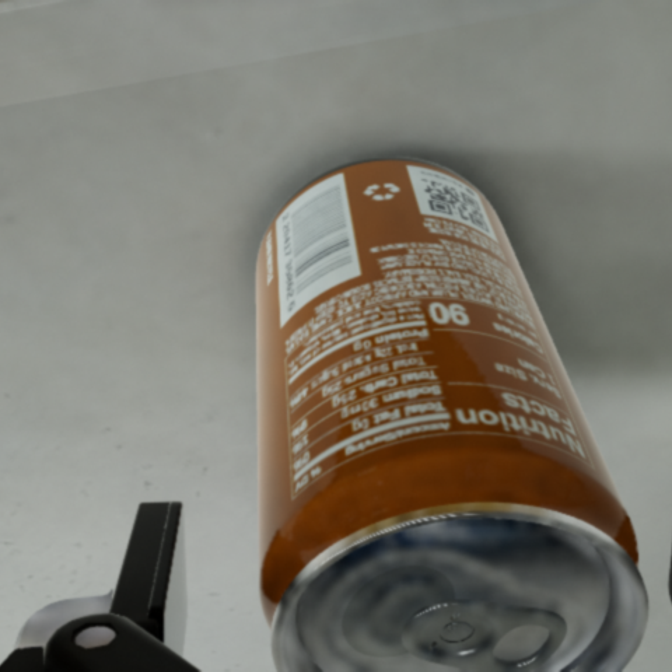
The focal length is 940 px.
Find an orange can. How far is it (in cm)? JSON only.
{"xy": [478, 450], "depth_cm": 12.5}
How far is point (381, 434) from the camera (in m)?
0.131
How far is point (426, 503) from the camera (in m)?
0.122
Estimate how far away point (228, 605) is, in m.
0.293
